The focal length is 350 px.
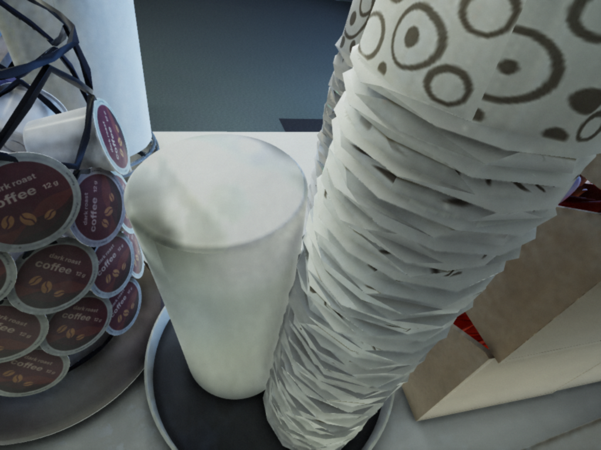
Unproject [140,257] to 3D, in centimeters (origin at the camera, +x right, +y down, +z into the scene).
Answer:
(-15.0, 3.1, 32.8)

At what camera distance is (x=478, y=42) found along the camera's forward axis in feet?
0.265

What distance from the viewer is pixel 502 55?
0.258 ft

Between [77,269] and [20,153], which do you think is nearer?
[20,153]

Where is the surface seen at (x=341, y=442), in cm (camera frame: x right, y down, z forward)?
(3.2, 16.6, 26.7)

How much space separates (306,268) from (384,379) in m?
0.073

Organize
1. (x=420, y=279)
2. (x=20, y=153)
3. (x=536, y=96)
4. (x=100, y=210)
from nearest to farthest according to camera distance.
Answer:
(x=536, y=96)
(x=420, y=279)
(x=20, y=153)
(x=100, y=210)

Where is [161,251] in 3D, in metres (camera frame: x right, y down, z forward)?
(-0.064, 0.012, 0.160)

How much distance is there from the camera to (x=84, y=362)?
0.997 ft

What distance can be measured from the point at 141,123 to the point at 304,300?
414mm

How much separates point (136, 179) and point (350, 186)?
0.386ft

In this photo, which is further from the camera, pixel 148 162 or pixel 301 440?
pixel 301 440

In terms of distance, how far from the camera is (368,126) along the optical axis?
4.36 inches

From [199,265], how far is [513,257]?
0.423 ft

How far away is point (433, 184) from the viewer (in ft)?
0.331

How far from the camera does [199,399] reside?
0.301 meters

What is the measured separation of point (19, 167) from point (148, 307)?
8.61 inches

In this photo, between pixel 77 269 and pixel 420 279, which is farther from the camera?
pixel 77 269

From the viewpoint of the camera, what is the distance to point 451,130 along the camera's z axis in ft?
0.294

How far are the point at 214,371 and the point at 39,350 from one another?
0.126m

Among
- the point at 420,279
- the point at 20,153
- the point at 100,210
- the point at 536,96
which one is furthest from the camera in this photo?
the point at 100,210

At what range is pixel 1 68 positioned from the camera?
25.2 centimetres

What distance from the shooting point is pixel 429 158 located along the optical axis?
10.0 centimetres
